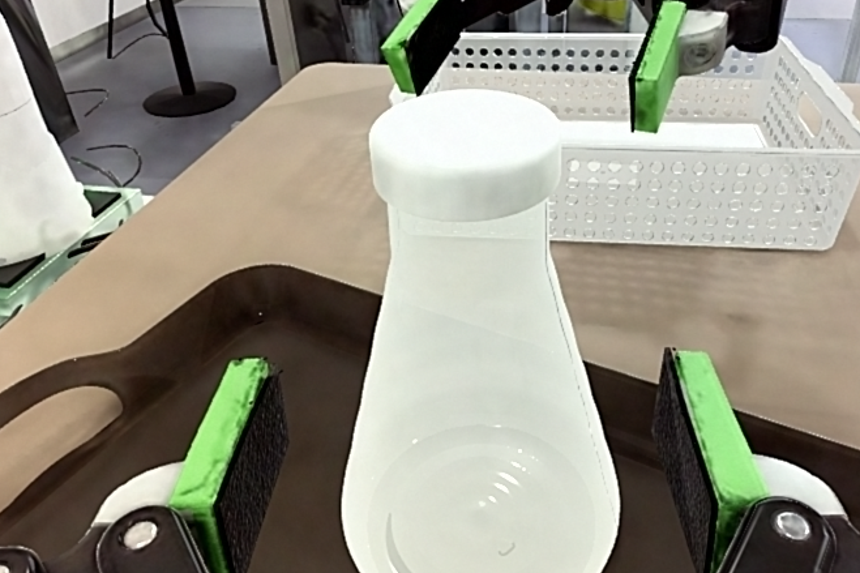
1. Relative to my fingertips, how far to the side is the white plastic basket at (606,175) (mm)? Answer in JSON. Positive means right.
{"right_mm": 80}
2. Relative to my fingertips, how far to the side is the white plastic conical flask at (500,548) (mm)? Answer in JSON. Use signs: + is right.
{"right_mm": 9}
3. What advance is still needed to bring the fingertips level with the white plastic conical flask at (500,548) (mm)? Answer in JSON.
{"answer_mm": 24}
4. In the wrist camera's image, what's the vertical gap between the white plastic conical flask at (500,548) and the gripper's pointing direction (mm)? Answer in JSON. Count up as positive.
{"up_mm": -93}
